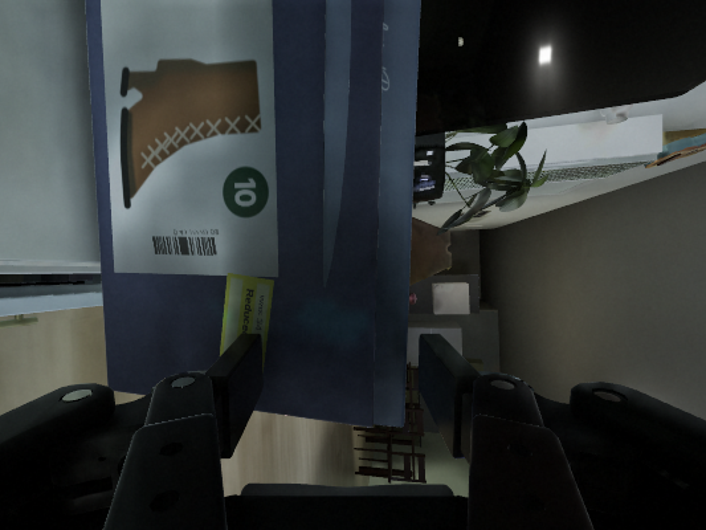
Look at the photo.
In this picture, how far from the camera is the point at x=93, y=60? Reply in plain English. The camera depth at the point at x=93, y=60 is 12.7 centimetres.
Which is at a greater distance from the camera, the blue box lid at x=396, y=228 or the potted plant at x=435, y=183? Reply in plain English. Of the blue box lid at x=396, y=228 and the potted plant at x=435, y=183, the more distant from the viewpoint is the potted plant.
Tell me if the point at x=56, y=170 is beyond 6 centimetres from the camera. Yes.
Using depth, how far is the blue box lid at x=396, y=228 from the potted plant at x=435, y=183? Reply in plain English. Going straight from the blue box lid at x=396, y=228 to the potted plant at x=435, y=183 covers 75.6 centimetres.
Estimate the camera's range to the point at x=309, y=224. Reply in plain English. The camera depth at the point at x=309, y=224 is 12.0 centimetres.
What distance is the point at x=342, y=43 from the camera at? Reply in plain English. The point at x=342, y=43 lies at roughly 11.2 centimetres from the camera.
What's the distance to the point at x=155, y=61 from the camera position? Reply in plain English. From the viewpoint of this photo, the point at x=155, y=61 is 12.3 centimetres away.
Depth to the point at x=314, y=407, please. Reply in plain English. The depth of the point at x=314, y=407 is 12.6 centimetres.
